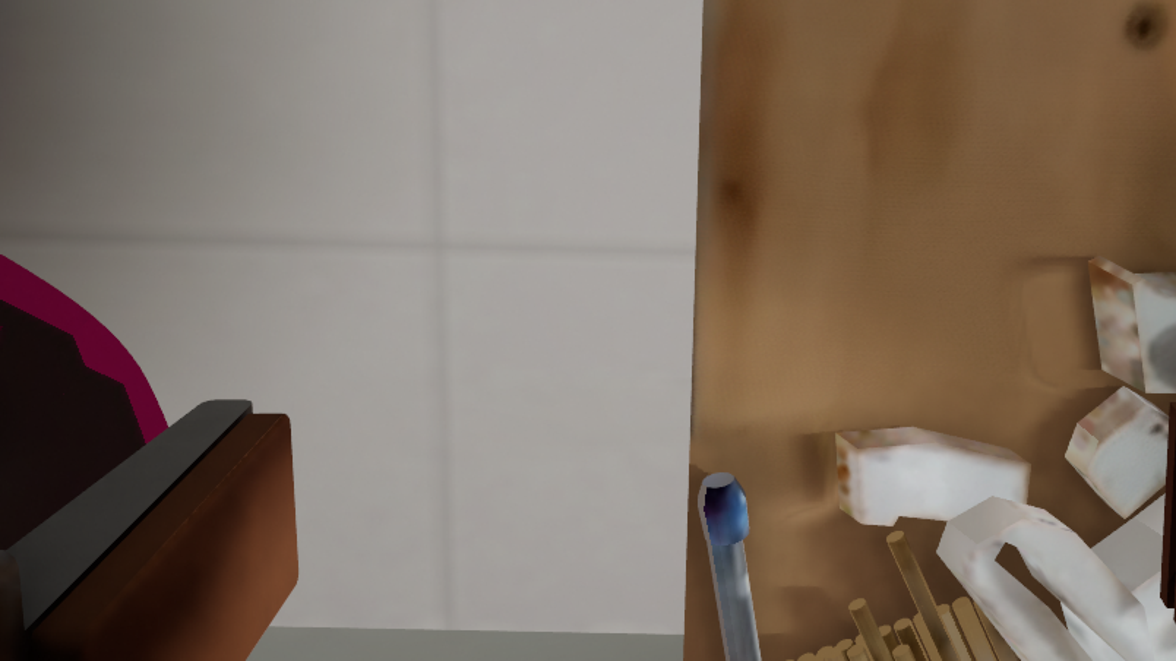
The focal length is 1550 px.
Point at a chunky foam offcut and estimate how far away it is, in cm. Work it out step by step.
Location: (1110, 445)
Opposite edges: (1092, 409), (1161, 487)
Size in pixels = sqrt((1161 - 1092)**2 + (487 - 409)**2) = 104 px
Physical size ~ 2.2 cm
Depth = focal length * physical size / size in pixels = 1550 * 2.2 / 104 = 32.8 cm
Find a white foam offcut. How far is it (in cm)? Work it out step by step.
Location: (907, 474)
Opposite edges: (838, 481), (1031, 466)
Size in pixels = sqrt((1031 - 838)**2 + (481 - 466)**2) = 194 px
Physical size ~ 4.2 cm
Depth = focal length * physical size / size in pixels = 1550 * 4.2 / 194 = 33.6 cm
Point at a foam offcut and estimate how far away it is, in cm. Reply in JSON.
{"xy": [1141, 329], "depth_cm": 32.1}
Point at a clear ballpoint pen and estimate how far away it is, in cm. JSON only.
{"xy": [732, 607], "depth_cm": 33.8}
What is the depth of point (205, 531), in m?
0.102
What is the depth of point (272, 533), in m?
0.116
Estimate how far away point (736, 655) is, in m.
0.342
